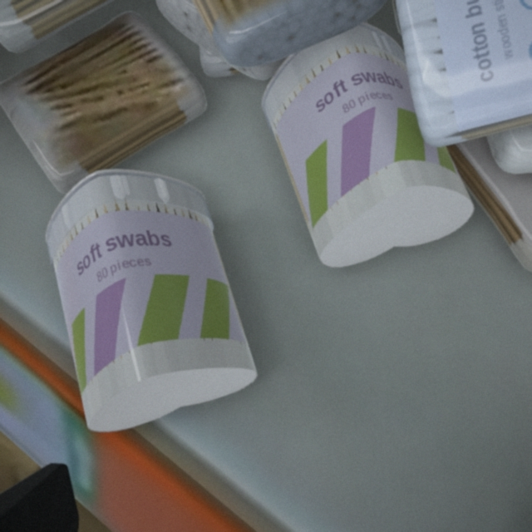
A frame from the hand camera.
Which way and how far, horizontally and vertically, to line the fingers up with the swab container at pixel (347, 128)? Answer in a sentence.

The planar move that aligns the end effector with the swab container at pixel (347, 128) is 9 mm right and 31 mm up.

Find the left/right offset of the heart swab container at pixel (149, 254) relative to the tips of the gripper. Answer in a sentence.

The lateral shift required before the jaws line up with the heart swab container at pixel (149, 254) is 55 mm left.

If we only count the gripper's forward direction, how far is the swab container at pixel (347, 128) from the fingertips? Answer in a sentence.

Moving straight along its axis, the tool tip reaches the level of the swab container at pixel (347, 128) after 142 mm.

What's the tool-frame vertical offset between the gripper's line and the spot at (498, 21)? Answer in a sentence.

In end-effector coordinates, the vertical delta from the gripper's pointing axis to the spot at (498, 21) is 67 mm up.

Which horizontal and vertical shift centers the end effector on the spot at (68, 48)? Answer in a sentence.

The in-plane displacement between the gripper axis and the spot at (68, 48) amounts to 112 mm left and 51 mm up.

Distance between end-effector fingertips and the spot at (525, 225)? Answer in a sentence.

The spot at (525, 225) sits 159 mm from the gripper's fingertips.

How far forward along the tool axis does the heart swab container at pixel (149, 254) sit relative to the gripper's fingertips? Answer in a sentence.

In the pointing direction, the distance still to close between the jaws and the heart swab container at pixel (149, 254) is 105 mm.

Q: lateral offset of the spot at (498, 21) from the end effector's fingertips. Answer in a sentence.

The TCP must translate sideways to align with the spot at (498, 21), by 53 mm right.

